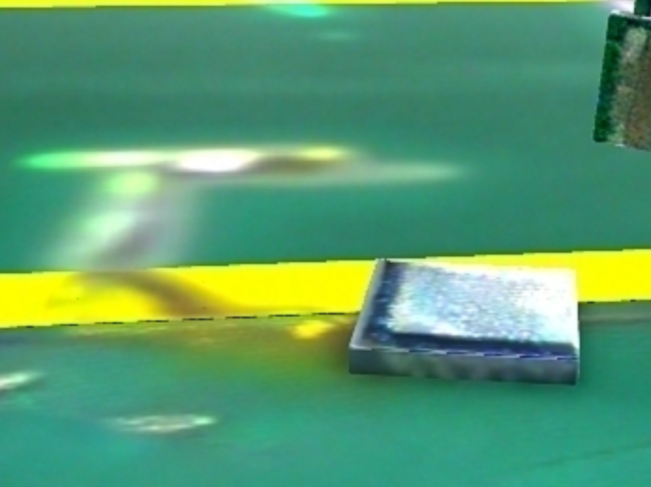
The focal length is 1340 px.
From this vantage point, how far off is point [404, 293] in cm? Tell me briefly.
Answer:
36.9 cm.
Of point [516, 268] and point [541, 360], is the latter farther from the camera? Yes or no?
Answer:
No
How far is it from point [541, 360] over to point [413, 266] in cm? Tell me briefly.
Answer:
~6.5 cm
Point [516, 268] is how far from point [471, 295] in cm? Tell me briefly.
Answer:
I get 2.4 cm.
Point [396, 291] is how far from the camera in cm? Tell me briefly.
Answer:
Around 37.0 cm.
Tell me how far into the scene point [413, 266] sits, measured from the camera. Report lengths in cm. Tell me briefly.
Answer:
It's roughly 38.6 cm from the lens.
